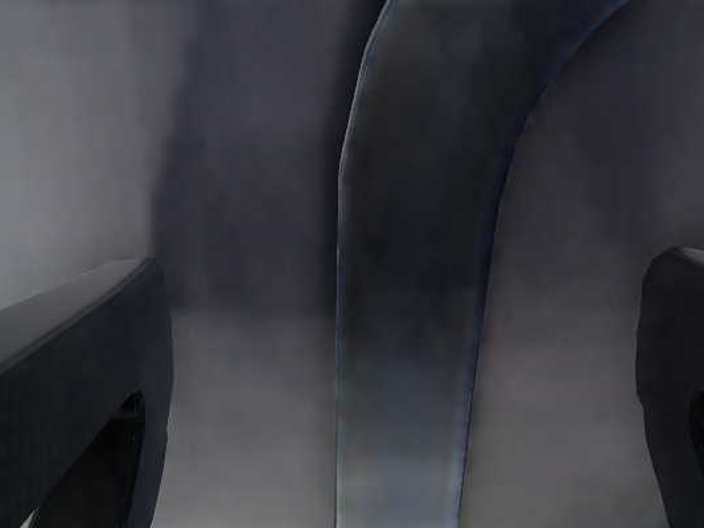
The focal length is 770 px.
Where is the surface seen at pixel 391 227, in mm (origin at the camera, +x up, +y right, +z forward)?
(4, 4, 79)

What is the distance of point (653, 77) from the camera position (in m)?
0.076

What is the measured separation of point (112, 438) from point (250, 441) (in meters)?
0.034

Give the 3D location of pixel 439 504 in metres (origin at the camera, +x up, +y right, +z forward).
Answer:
(-0.032, 0.011, 0.102)

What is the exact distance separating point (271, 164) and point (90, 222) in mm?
21

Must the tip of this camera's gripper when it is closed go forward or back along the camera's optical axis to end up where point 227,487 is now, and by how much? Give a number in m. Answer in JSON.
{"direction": "forward", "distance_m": 0.024}

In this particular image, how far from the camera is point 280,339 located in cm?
9.2

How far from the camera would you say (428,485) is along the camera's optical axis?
0.100m

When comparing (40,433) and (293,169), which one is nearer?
(40,433)

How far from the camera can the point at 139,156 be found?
78 millimetres

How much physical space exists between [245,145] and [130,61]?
1.4 centimetres

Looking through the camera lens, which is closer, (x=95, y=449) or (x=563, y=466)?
(x=95, y=449)

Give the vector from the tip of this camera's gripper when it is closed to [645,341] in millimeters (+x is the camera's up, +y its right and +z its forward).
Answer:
(-4, 25, 1)

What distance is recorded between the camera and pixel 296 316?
0.295ft

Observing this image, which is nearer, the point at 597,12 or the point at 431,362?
the point at 597,12

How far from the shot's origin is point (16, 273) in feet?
0.279

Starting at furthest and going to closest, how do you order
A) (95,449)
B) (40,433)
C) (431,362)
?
(431,362) → (95,449) → (40,433)

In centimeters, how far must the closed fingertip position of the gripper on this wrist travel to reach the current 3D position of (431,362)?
1.1

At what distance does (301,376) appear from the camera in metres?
0.095

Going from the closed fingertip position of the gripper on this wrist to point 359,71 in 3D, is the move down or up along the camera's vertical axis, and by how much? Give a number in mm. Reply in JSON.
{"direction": "up", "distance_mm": 22}

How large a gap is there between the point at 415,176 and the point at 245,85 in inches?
0.74

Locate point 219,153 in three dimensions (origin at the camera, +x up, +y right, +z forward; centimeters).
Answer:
(1.1, -1.3, 7.8)

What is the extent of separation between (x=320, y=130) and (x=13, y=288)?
0.040 m

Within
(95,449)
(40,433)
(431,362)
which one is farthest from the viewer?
(431,362)

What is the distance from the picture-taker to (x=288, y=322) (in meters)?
0.090

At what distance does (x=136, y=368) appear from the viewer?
2.60 inches
